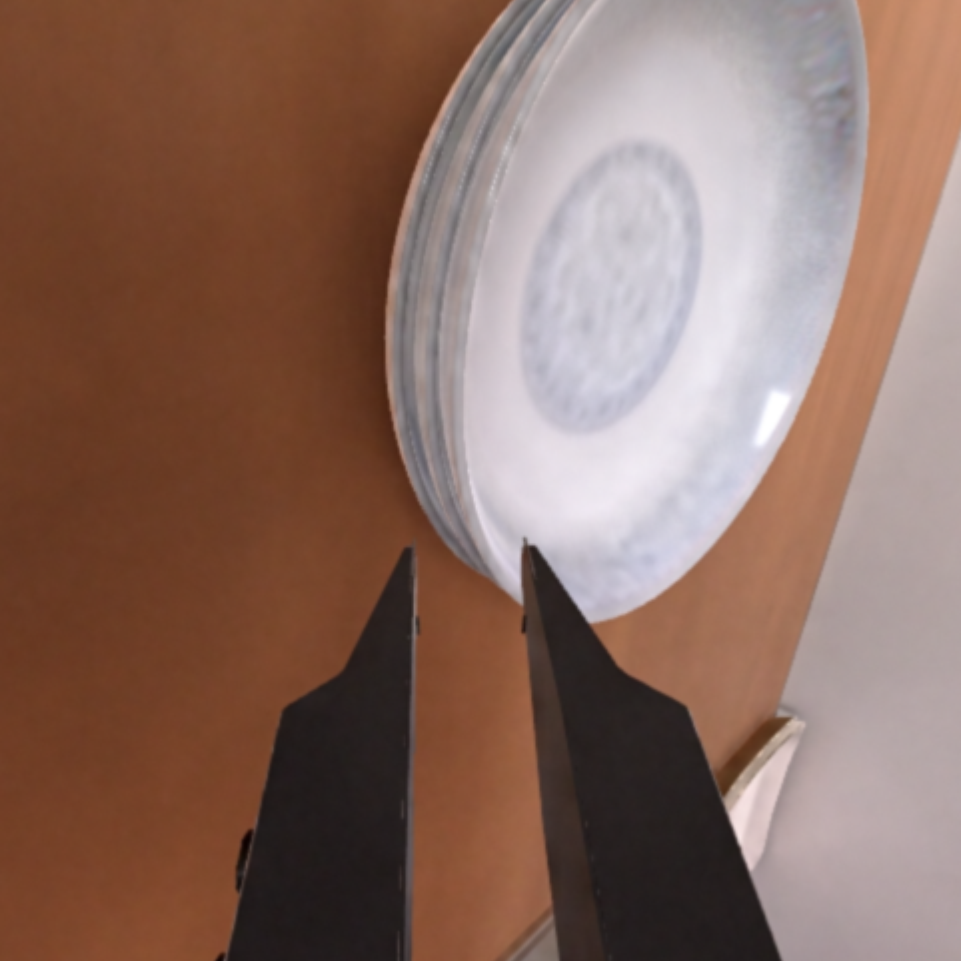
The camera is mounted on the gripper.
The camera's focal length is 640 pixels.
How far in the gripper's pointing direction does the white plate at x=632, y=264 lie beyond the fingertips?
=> 0.137 m along the approach axis.
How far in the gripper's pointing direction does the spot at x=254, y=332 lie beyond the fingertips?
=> 0.084 m along the approach axis.
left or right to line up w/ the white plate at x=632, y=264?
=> Should be right.
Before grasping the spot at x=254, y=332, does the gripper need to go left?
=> yes
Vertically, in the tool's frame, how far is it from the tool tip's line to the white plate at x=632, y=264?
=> Offset is 0.004 m up.
